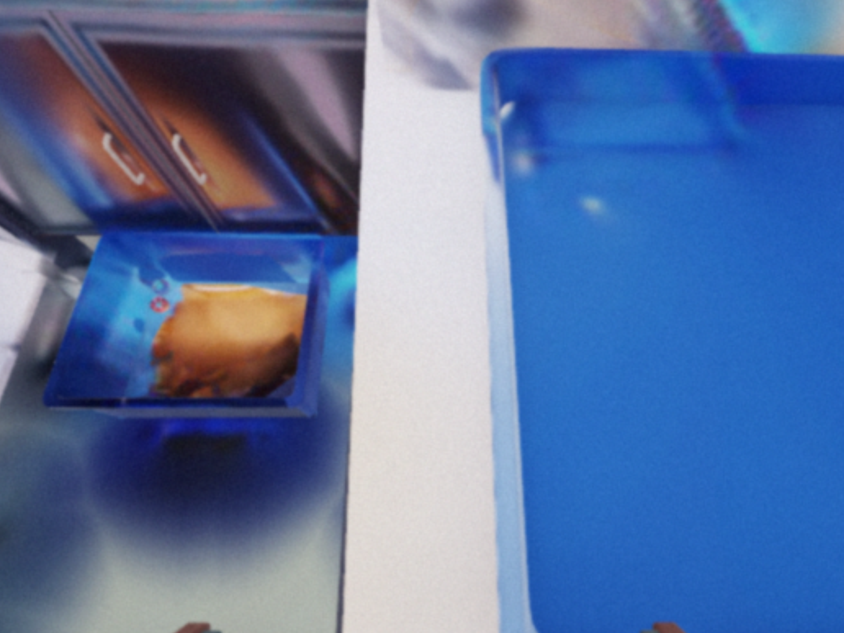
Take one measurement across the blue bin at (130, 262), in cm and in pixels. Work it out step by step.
True size ≈ 36.9 cm
Edge pixels: (186, 232), (186, 417)
Apparent size = 417 − 232 = 185 px
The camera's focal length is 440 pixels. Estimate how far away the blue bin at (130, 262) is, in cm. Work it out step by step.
Depth = focal length × true size ÷ apparent size = 440 × 36.9 ÷ 185 = 87.8 cm
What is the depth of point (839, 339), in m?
0.25
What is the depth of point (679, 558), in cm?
20.3
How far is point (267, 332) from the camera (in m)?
0.97
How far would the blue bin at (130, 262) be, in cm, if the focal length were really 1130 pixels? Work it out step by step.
Depth = focal length × true size ÷ apparent size = 1130 × 36.9 ÷ 185 = 225.4 cm
